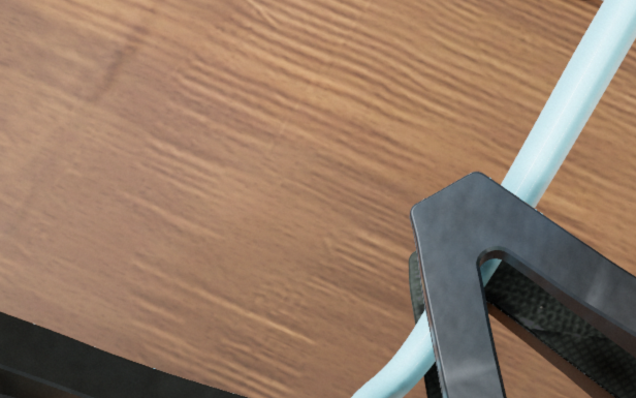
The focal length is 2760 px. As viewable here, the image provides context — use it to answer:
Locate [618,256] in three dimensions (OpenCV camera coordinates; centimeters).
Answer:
(7.4, 1.4, 68.2)

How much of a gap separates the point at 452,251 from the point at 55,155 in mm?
229

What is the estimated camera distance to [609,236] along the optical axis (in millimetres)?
684

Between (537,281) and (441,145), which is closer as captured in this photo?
(537,281)

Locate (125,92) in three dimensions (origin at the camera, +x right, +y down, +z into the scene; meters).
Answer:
(-0.049, -0.027, 0.699)

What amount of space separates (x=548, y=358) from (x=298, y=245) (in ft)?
0.58

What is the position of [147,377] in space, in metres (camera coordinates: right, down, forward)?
(-0.030, 0.031, 0.477)

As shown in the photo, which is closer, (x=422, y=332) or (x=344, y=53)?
(x=422, y=332)

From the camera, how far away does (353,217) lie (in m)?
0.69

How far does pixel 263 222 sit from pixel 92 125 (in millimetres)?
51

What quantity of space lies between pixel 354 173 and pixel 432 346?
0.647 feet

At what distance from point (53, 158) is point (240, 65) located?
0.173ft

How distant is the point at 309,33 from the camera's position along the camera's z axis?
0.70 m

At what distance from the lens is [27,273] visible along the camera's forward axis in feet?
2.25

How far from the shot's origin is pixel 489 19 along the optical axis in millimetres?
703

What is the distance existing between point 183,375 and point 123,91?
0.250 ft

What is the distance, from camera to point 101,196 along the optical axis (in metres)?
0.69

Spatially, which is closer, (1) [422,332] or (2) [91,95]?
(1) [422,332]

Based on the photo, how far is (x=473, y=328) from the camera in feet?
1.56

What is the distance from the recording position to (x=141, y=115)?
2.286 ft

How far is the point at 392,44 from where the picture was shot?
0.70m
